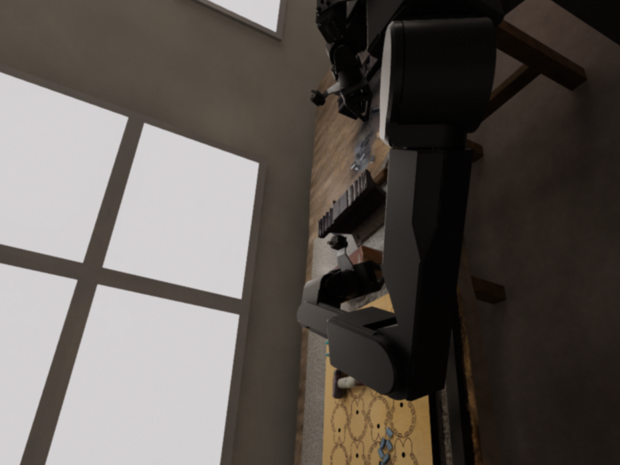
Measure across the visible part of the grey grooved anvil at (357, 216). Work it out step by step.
True size ≈ 13.7 cm
Endpoints: (338, 199), (375, 233)
Apparent size = sqrt((375 - 338)^2 + (233 - 199)^2) = 50 px
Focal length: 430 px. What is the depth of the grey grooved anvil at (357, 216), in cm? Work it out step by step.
Distance = focal length * true size / apparent size = 430 * 13.7 / 50 = 117.8 cm
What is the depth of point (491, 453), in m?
0.750
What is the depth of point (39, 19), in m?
1.695
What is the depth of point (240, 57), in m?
2.089
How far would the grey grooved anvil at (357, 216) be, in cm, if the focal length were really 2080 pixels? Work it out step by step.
Distance = focal length * true size / apparent size = 2080 * 13.7 / 50 = 569.9 cm
